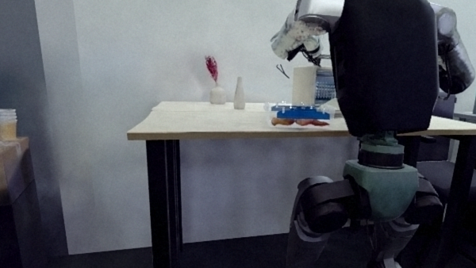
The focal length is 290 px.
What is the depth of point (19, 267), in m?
0.984
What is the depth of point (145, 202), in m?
1.510
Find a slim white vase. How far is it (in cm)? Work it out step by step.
Location: (239, 89)
Opposite edges: (239, 76), (239, 109)
Size in pixels = 109 - 76 = 33 px
True size: about 13.1 cm
Depth = focal length * true size / size in pixels = 290 * 13.1 / 33 = 115.1 cm
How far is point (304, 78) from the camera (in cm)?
110.0
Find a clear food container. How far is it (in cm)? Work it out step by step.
Location: (274, 115)
Opposite edges: (266, 114), (333, 115)
Size in pixels = sqrt((333 - 266)^2 + (115 - 114)^2) = 67 px
True size: about 19.2 cm
Depth = focal length * true size / size in pixels = 290 * 19.2 / 67 = 83.1 cm
